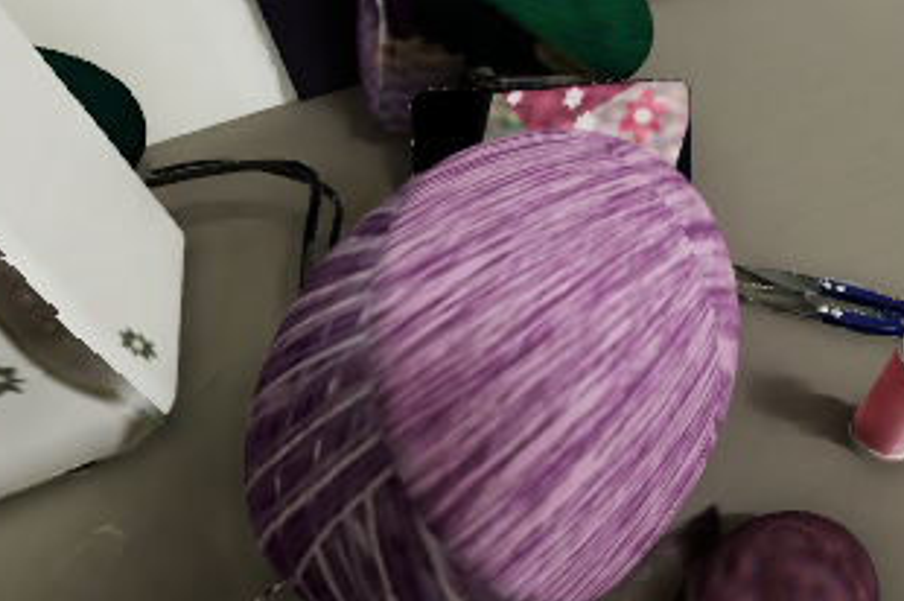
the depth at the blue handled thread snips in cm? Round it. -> around 26 cm
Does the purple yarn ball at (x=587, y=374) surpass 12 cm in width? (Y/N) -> Y
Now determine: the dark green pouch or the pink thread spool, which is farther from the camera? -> the dark green pouch
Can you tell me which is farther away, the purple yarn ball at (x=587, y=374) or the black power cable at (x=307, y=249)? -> the black power cable
